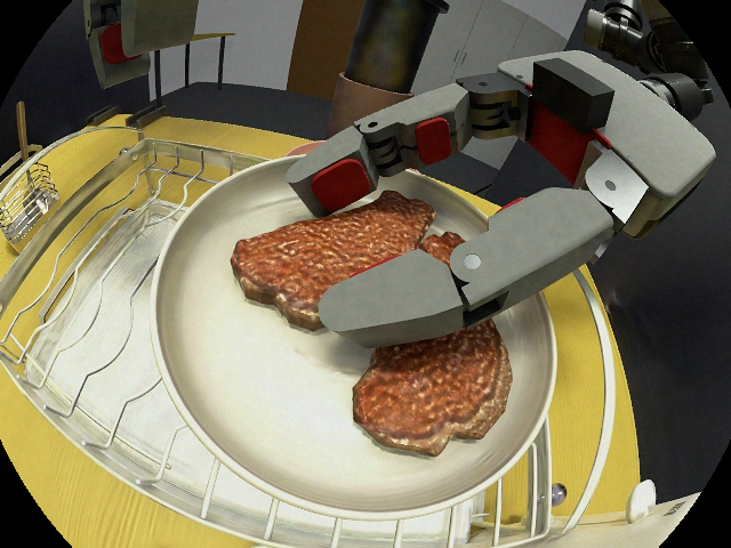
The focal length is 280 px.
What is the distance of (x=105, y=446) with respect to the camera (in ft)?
0.249

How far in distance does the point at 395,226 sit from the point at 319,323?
0.083m

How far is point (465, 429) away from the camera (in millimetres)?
103

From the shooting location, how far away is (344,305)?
100 mm

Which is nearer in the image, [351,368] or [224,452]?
[224,452]

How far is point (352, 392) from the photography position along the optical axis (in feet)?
0.381

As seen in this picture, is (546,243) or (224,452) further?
(546,243)

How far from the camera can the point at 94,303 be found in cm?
16.3

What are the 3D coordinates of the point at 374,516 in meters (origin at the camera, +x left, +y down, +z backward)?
(-0.003, 0.073, -0.060)

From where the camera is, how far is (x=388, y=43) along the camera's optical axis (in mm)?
351

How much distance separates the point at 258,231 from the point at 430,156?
0.114 metres

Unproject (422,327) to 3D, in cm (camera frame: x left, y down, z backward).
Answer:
(-2.1, 2.0, -10.0)

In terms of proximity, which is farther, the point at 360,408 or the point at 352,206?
the point at 352,206

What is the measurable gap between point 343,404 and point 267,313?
57mm

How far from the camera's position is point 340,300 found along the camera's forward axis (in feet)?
0.332

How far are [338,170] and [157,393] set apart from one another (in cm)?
19.6

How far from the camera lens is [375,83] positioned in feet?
1.347

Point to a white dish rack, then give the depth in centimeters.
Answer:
(139, 147), 20.5 centimeters
